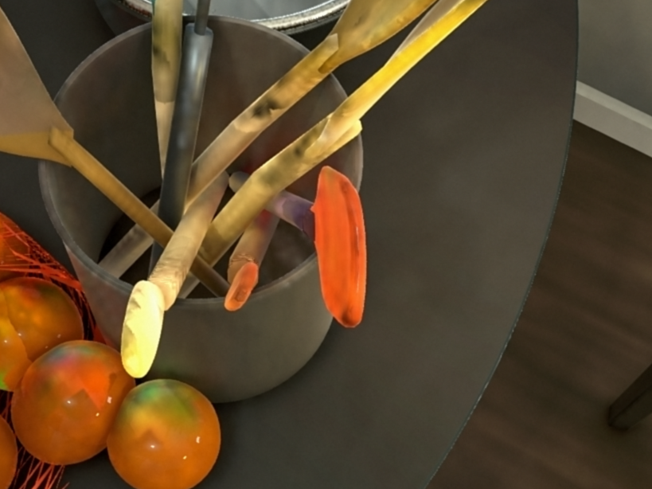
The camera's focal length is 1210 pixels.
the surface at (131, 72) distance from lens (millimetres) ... 539
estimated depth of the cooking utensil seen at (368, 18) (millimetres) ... 474
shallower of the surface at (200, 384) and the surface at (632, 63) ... surface at (200, 384)
